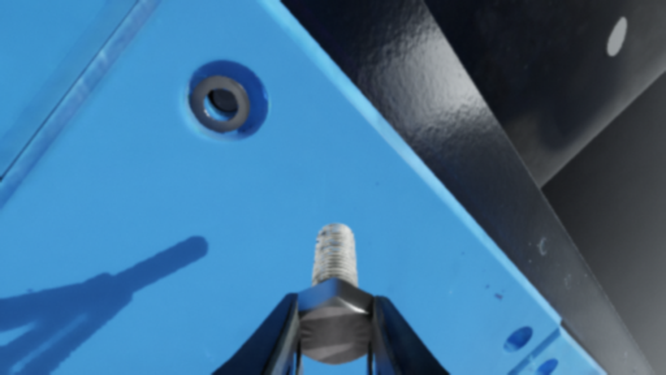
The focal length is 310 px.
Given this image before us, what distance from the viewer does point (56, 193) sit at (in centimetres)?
15.0

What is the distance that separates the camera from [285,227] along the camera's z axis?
198 millimetres

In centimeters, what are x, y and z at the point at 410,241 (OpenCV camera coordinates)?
(5.9, 4.1, 23.8)

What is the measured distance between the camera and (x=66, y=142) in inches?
5.65

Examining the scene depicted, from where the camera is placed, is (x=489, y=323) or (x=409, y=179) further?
(x=489, y=323)

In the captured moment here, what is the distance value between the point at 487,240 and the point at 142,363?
278 millimetres

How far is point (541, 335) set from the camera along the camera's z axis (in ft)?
1.21

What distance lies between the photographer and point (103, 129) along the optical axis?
14.6 centimetres

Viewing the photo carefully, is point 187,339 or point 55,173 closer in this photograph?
point 55,173

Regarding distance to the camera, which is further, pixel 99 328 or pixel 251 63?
pixel 99 328

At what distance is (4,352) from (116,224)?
0.10 meters

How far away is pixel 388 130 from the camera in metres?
0.20

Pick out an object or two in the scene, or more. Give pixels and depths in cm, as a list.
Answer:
- gray washer (199, 91): 16.2 cm
- silver bolt (324, 332): 8.7 cm

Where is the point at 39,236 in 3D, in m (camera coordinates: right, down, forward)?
(-0.146, 0.024, 0.156)

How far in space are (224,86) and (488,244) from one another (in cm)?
24.4

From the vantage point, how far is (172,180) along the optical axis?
0.541ft

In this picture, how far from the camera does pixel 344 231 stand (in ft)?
0.41

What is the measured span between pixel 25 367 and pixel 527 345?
454 mm
